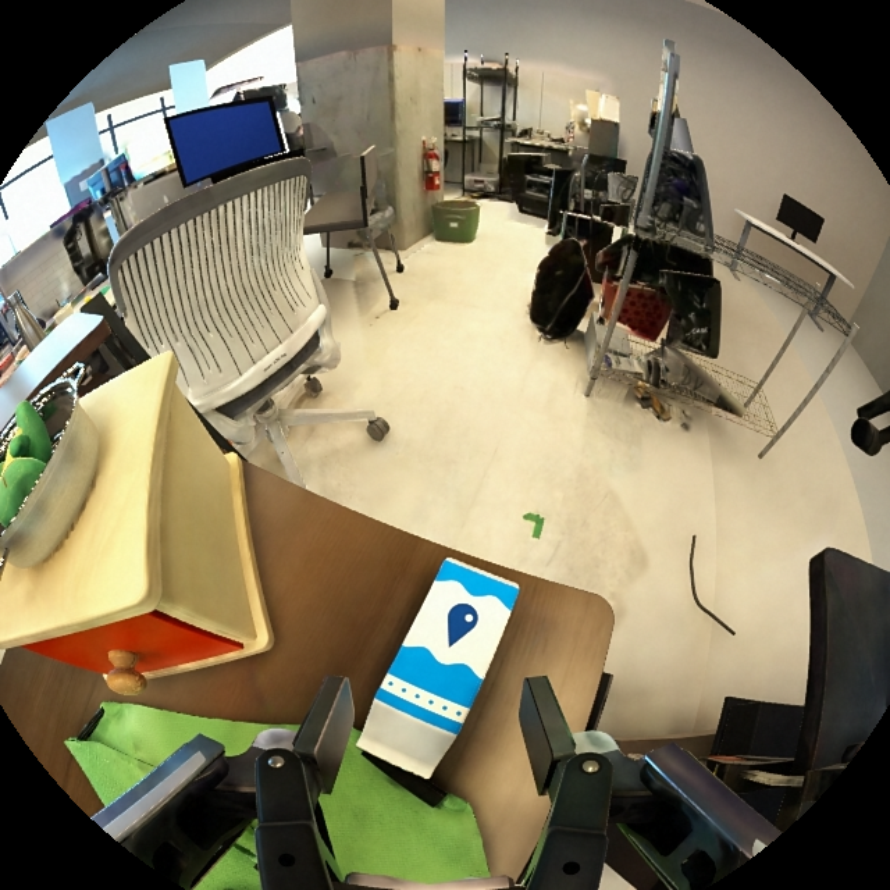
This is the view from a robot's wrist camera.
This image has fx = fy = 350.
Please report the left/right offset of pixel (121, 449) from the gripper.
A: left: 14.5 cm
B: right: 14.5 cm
A: left: 14.5 cm
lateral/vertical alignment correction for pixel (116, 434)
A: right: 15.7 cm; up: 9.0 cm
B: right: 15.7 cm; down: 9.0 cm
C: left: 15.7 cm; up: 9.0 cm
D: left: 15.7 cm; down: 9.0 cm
C: left: 15.7 cm; up: 9.0 cm
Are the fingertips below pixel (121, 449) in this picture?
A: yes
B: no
A: yes
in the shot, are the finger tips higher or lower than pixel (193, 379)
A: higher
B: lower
B: lower
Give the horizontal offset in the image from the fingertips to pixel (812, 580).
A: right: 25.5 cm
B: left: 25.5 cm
A: right: 25.5 cm
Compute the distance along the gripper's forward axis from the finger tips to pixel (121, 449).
1.5 cm
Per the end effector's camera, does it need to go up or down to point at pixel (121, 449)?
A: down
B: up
B: up
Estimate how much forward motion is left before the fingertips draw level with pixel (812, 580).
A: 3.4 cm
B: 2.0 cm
A: 3.4 cm
